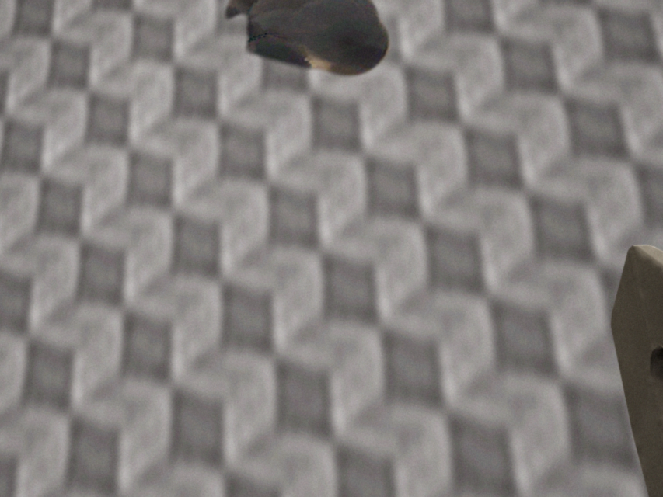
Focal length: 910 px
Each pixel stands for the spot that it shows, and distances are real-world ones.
dist pixel (642, 283) to pixel (645, 337) = 0.3 inches.
straight-line distance pixel (628, 313) to pixel (652, 251) = 0.4 inches.
pixel (642, 321) camera distance = 4.7 inches.
pixel (635, 409) depth estimate = 4.8 inches.
distance camera to pixel (652, 251) = 4.7 inches.
pixel (628, 313) camera depth = 4.9 inches.
range to pixel (631, 250) = 4.8 inches.
depth at pixel (642, 283) = 4.7 inches.
